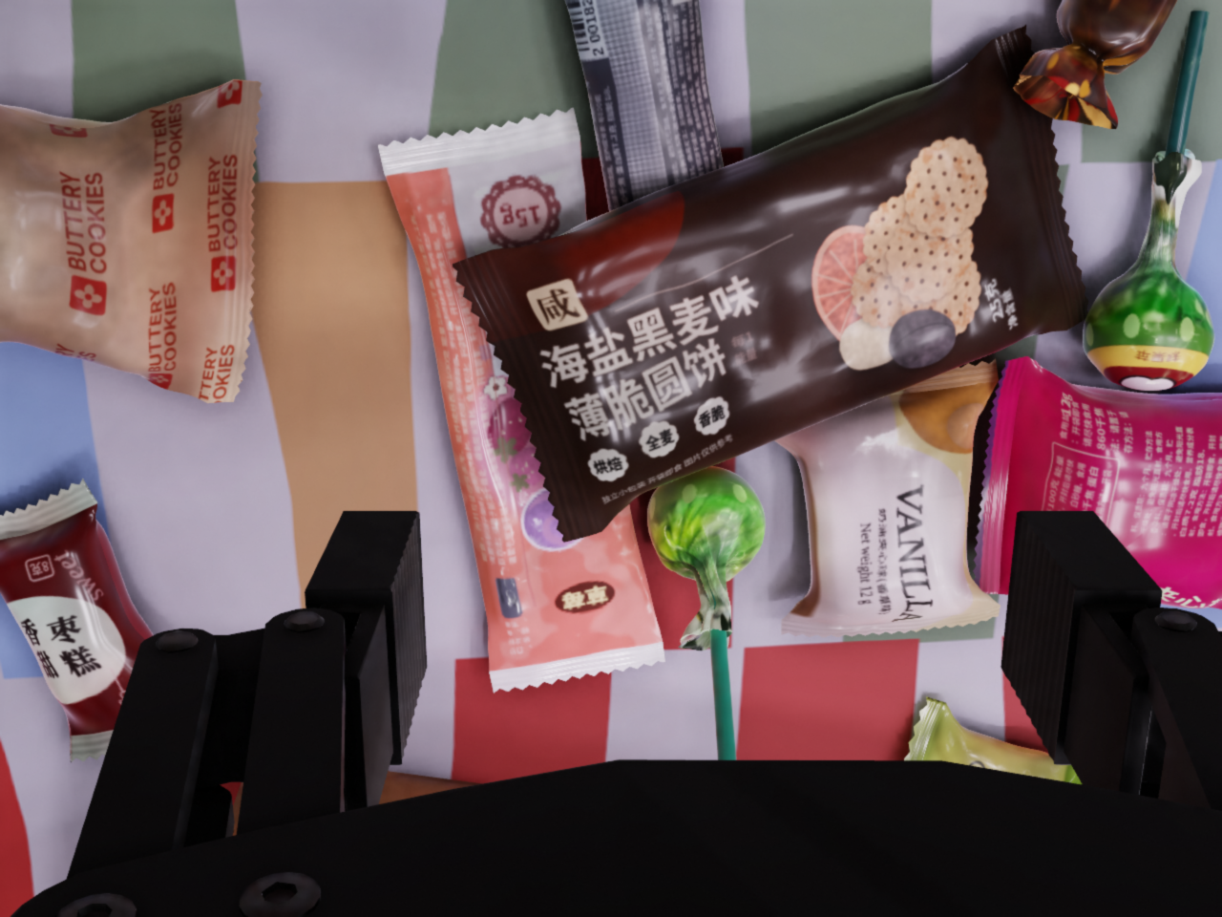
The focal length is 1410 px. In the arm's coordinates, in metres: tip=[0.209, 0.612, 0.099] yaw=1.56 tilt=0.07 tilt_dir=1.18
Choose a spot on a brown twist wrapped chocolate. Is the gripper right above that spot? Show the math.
Brown twist wrapped chocolate: at (1063, 91)
Where the gripper would land: (622, 291)
Error right in the image ≈ 0.089 m
Error up in the image ≈ 0.034 m
Image right, in the arm's axes = (cos(yaw), sin(yaw)) = (cos(1.56), sin(1.56)) = (0.011, 1.000)
Image up, in the arm's axes = (-sin(yaw), cos(yaw)) = (-1.000, 0.011)
Move = error right × image right + error up × image up = 0.089 × (0.011, 1.000) + 0.034 × (-1.000, 0.011) = (-0.033, 0.089) m
New position = tip + move = (0.209, 0.612) + (-0.033, 0.089) = (0.176, 0.701) m
Distance to move = √((-0.033)² + 0.089²) = 0.095 m
Lined up (within 0.02 m)? 0.095 ≥ 0.02, so no
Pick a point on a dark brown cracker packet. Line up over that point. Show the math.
Dark brown cracker packet: at (764, 283)
Where the gripper would land: (622, 291)
Error right in the image ≈ 0.028 m
Error up in the image ≈ -0.001 m
Image right, in the arm's axes = (cos(yaw), sin(yaw)) = (cos(1.56), sin(1.56)) = (0.011, 1.000)
Image up, in the arm's axes = (-sin(yaw), cos(yaw)) = (-1.000, 0.011)
Move = error right × image right + error up × image up = 0.028 × (0.011, 1.000) + (-0.001) × (-1.000, 0.011) = (0.001, 0.028) m
New position = tip + move = (0.209, 0.612) + (0.001, 0.028) = (0.210, 0.640) m
Distance to move = √(0.001² + 0.028²) = 0.028 m
Lined up already (within 0.02 m)? 0.028 ≥ 0.02, so no
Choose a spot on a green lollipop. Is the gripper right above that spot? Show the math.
Green lollipop: at (1141, 313)
Where the gripper would land: (622, 291)
Error right in the image ≈ 0.108 m
Error up in the image ≈ -0.010 m
Image right, in the arm's axes = (cos(yaw), sin(yaw)) = (cos(1.56), sin(1.56)) = (0.011, 1.000)
Image up, in the arm's axes = (-sin(yaw), cos(yaw)) = (-1.000, 0.011)
Move = error right × image right + error up × image up = 0.108 × (0.011, 1.000) + (-0.010) × (-1.000, 0.011) = (0.011, 0.108) m
New position = tip + move = (0.209, 0.612) + (0.011, 0.108) = (0.220, 0.720) m
Distance to move = √(0.011² + 0.108²) = 0.109 m
Lined up (within 0.02 m)? 0.109 ≥ 0.02, so no
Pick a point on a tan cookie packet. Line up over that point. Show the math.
Tan cookie packet: at (92, 198)
Where the gripper would land: (622, 291)
Error right in the image ≈ -0.093 m
Error up in the image ≈ 0.020 m
Image right, in the arm's axes = (cos(yaw), sin(yaw)) = (cos(1.56), sin(1.56)) = (0.011, 1.000)
Image up, in the arm's axes = (-sin(yaw), cos(yaw)) = (-1.000, 0.011)
Move = error right × image right + error up × image up = -0.093 × (0.011, 1.000) + 0.020 × (-1.000, 0.011) = (-0.021, -0.093) m
New position = tip + move = (0.209, 0.612) + (-0.021, -0.093) = (0.188, 0.519) m
Distance to move = √((-0.021)² + (-0.093)²) = 0.095 m
Lined up already (within 0.02 m)? 0.095 ≥ 0.02, so no
